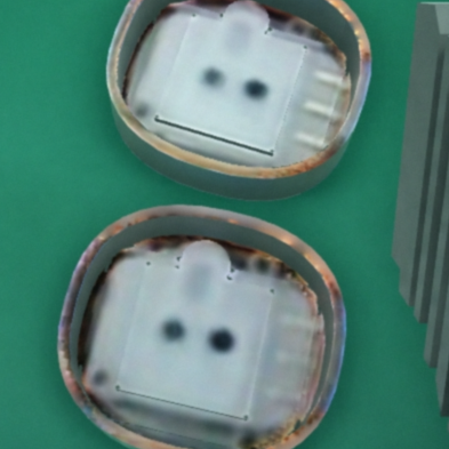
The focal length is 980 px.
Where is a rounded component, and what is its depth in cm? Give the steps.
Position in the image: (166, 367)
Edge pixels: (58, 329), (345, 329)
Apparent size = 345 - 58 = 287 px
Real size ~ 2.9 cm
Distance = focal length * real size / apparent size = 980 * 2.9 / 287 = 9.9 cm
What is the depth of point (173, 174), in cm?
10.9
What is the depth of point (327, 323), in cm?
10.3
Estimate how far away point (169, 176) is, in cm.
11.1
